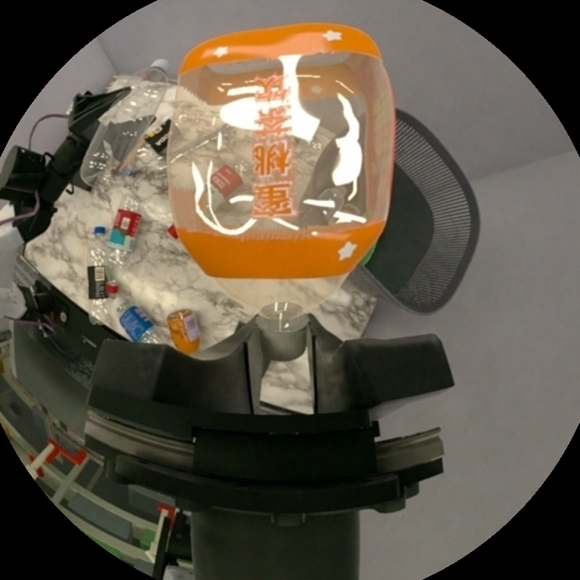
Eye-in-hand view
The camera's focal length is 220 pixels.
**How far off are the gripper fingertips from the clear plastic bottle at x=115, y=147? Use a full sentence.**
The distance separating the clear plastic bottle at x=115, y=147 from the fingertips is 23.7 cm.

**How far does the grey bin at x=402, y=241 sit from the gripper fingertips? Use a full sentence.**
The distance separating the grey bin at x=402, y=241 from the fingertips is 39.3 cm.

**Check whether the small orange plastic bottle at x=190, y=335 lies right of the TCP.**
Nope

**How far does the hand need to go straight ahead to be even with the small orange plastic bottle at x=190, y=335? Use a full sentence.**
Looking down the gripper's axis, the fingertips are behind the small orange plastic bottle at x=190, y=335 by 11.9 cm.

